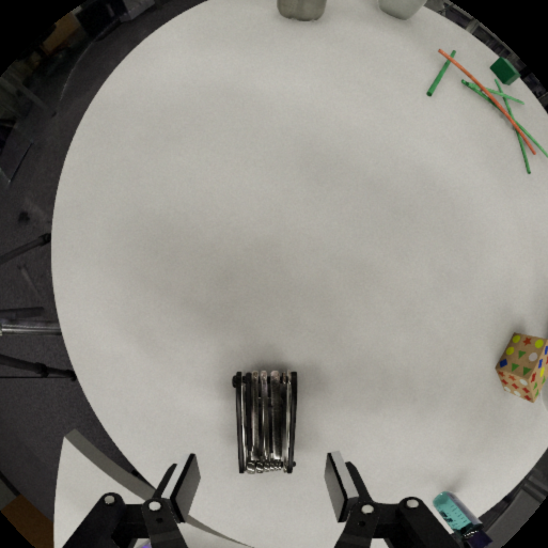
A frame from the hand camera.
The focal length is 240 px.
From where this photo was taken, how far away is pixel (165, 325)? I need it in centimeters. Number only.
16.8
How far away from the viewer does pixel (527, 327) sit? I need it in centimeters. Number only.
17.8
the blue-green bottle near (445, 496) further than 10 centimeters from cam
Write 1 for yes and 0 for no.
1
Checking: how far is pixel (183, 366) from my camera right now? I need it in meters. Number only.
0.166
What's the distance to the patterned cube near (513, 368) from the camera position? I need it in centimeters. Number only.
14.8
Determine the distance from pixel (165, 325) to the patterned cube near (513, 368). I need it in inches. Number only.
13.8
